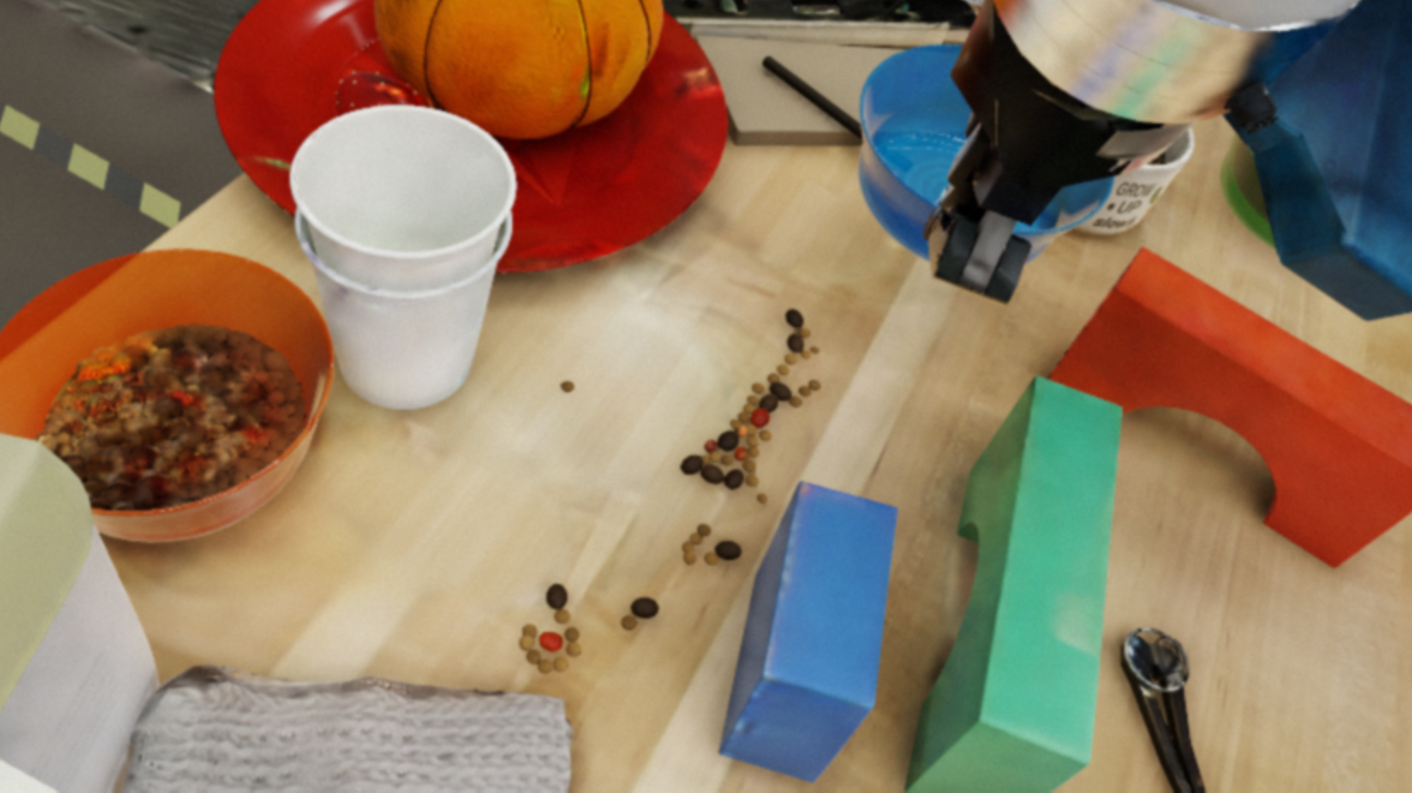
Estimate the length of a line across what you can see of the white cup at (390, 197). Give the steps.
Actual size ≈ 7.6 cm
Edge pixels: (293, 197), (514, 197)
Size in pixels = 514 - 293 = 221 px
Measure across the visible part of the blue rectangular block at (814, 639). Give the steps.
Actual size ≈ 10.2 cm
Edge pixels: (786, 774), (845, 493)
Size in pixels = √((845 - 786)² + (774 - 493)²) = 287 px
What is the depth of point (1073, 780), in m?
0.427
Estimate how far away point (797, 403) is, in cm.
51.4
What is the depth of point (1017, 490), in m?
0.416
